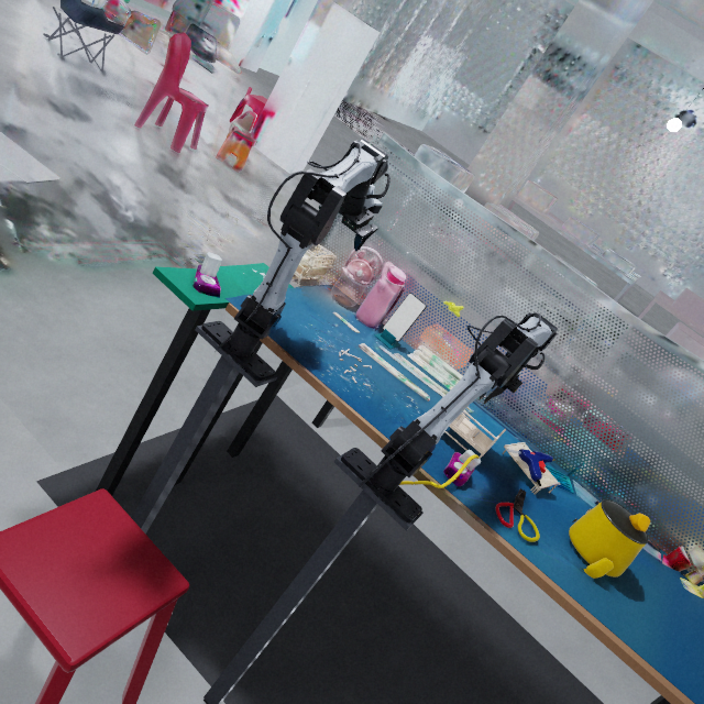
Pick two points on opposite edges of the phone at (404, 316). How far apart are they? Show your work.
Actual span ≈ 14.2 cm
Endpoints: (391, 334), (419, 298)
Span in the image = √((419 − 391)² + (334 − 298)²) = 46 px
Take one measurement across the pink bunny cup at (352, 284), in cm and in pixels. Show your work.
Actual span ≈ 21.2 cm
Endpoints: (342, 305), (372, 248)
Span in the image = √((372 − 342)² + (305 − 248)²) = 64 px
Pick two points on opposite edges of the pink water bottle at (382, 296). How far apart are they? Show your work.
Actual span ≈ 9.2 cm
Endpoints: (370, 289), (395, 303)
Span in the image = √((395 − 370)² + (303 − 289)²) = 29 px
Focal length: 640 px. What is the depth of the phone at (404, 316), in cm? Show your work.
Distance = focal length × actual span ÷ span in the image = 640 × 14.2 ÷ 46 = 197.6 cm
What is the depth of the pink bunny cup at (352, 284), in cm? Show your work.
Distance = focal length × actual span ÷ span in the image = 640 × 21.2 ÷ 64 = 212.0 cm
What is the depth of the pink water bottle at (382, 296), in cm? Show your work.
Distance = focal length × actual span ÷ span in the image = 640 × 9.2 ÷ 29 = 203.0 cm
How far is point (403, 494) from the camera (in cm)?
138.6
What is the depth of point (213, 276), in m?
1.721
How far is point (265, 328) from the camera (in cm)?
146.6
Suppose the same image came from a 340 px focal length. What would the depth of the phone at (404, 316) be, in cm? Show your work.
Distance = focal length × actual span ÷ span in the image = 340 × 14.2 ÷ 46 = 105.0 cm
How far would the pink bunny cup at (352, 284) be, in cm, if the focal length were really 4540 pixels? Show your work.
Distance = focal length × actual span ÷ span in the image = 4540 × 21.2 ÷ 64 = 1503.9 cm
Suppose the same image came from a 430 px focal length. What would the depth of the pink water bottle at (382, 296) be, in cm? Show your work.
Distance = focal length × actual span ÷ span in the image = 430 × 9.2 ÷ 29 = 136.4 cm
